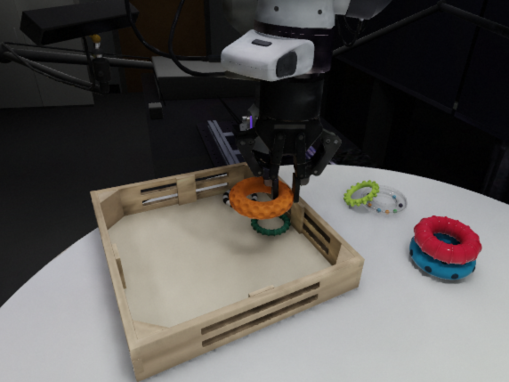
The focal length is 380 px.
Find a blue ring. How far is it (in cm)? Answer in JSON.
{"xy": [425, 259], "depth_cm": 54.1}
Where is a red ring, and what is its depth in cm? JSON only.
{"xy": [467, 245], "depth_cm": 52.8}
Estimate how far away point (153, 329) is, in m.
0.370
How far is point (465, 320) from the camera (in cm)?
48.3
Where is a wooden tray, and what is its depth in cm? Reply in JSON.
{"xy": [166, 269], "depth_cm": 50.9}
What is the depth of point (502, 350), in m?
0.449
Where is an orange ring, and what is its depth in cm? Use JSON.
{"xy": [280, 208], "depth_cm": 49.4}
